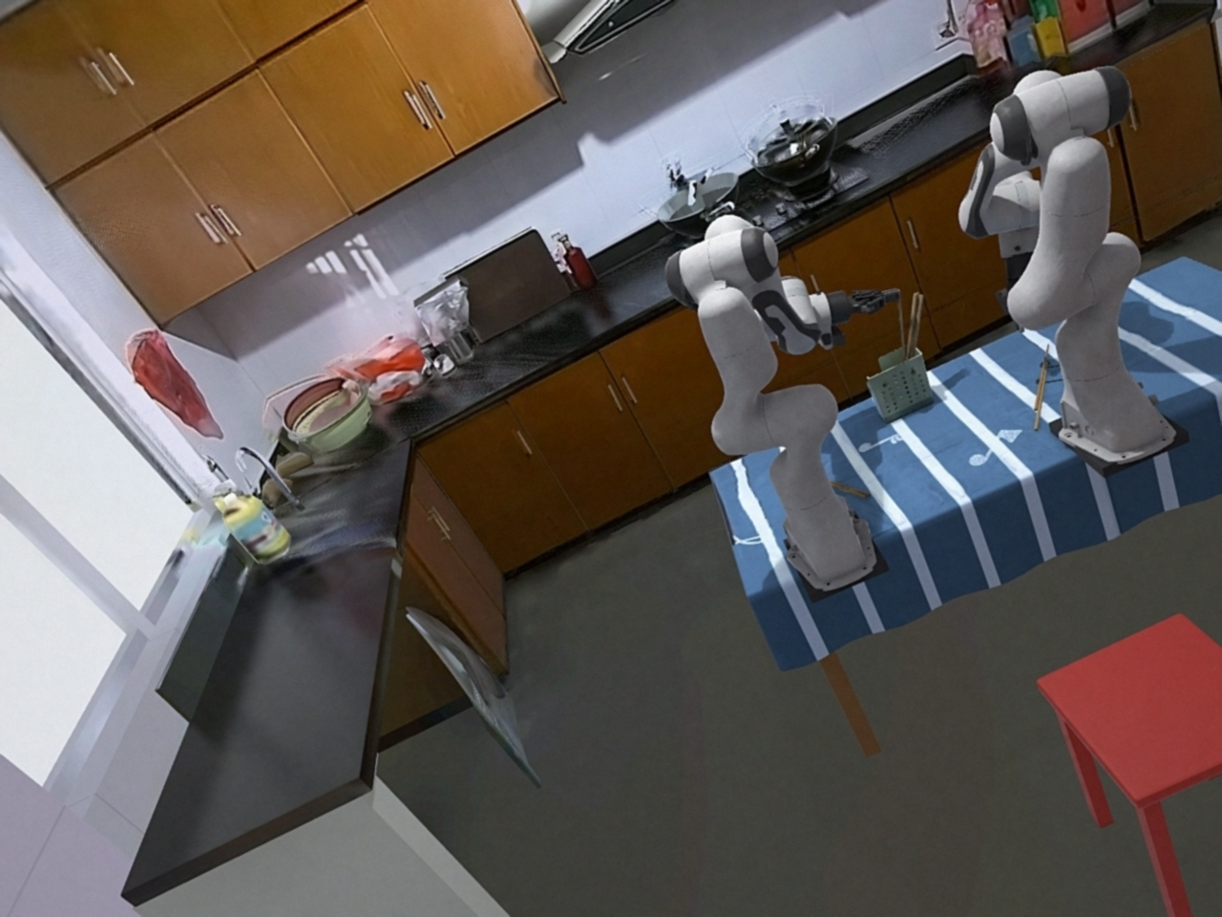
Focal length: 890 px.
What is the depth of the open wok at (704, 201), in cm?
335.3
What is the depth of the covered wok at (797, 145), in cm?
333.4
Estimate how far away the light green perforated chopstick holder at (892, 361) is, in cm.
206.2
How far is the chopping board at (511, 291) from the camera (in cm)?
358.2
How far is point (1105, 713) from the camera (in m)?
1.585
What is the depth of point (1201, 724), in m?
1.491
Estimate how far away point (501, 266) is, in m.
3.639
